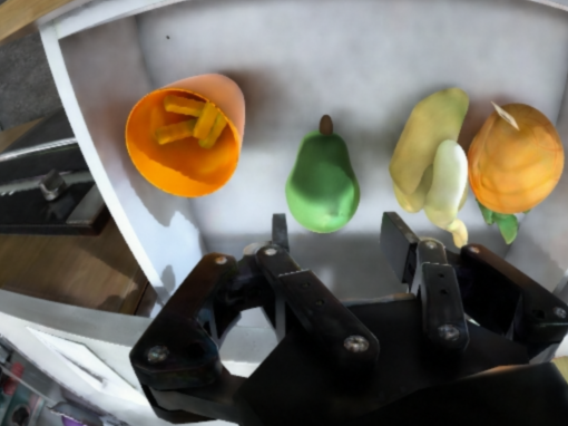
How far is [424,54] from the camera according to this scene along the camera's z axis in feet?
0.674

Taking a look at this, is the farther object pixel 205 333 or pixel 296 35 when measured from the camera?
pixel 296 35

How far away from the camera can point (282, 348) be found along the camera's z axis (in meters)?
0.079

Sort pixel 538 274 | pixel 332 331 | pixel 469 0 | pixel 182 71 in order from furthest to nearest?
pixel 538 274
pixel 182 71
pixel 469 0
pixel 332 331

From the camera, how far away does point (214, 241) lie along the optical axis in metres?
0.355

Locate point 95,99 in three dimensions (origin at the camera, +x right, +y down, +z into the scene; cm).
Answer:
(-12.1, -7.2, 17.3)

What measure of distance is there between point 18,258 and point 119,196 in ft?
0.939

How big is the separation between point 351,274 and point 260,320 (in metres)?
0.167

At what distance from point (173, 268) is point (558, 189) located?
0.372 metres

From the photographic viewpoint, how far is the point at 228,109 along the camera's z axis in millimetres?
180

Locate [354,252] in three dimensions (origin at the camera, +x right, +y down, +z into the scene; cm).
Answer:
(7.8, 4.4, 34.5)

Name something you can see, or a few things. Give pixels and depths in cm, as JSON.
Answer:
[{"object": "cardboard box", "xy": [1, 414], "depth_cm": 50.8}, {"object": "green toy pear", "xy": [331, 195], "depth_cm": 21.8}, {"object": "orange toy fruit", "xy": [529, 156], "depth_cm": 17.0}]

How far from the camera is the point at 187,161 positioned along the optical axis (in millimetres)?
236

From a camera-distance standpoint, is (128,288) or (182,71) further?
(128,288)

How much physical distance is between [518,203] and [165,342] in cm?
23.6

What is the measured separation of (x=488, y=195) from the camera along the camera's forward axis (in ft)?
0.672

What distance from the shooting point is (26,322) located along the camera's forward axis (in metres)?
0.229

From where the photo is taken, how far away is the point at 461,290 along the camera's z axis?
0.390 ft
